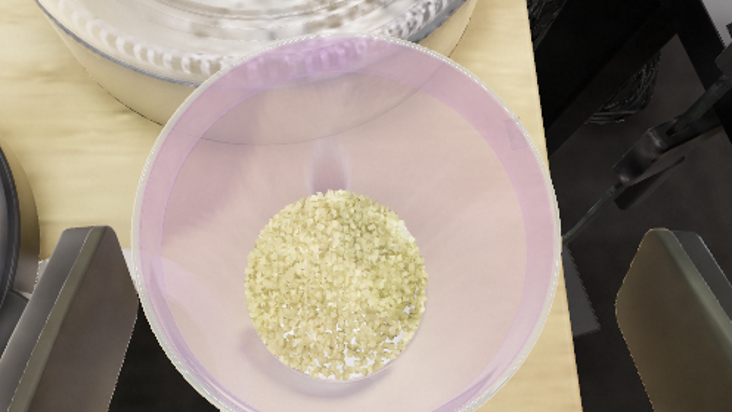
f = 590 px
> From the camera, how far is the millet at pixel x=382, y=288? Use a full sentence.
Relative to the camera, the millet at pixel x=382, y=288 sits at a depth of 17.5 cm.
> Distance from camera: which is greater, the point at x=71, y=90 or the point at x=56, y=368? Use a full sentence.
Of the point at x=71, y=90 and the point at x=56, y=368, the one sitting further away is the point at x=71, y=90.
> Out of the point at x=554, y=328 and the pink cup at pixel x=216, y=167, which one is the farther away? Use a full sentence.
Measured from the camera, the farther of the point at x=554, y=328 and the pink cup at pixel x=216, y=167 is the point at x=554, y=328.
